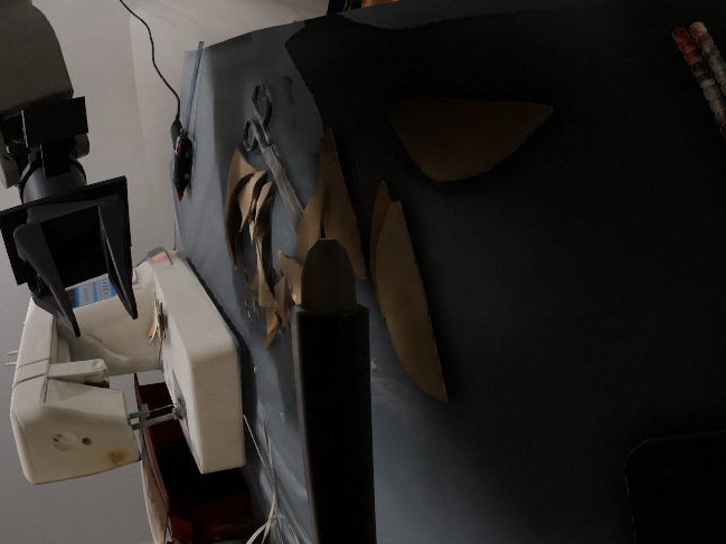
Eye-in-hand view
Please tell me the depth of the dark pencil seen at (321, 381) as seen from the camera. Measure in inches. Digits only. 2.0
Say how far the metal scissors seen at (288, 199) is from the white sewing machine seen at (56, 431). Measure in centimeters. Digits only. 33.7
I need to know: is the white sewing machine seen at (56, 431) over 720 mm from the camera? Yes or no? No.
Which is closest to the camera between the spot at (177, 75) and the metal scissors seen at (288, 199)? metal scissors seen at (288, 199)
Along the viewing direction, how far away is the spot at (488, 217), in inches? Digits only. 7.1
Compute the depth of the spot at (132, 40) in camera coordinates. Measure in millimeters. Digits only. 1180
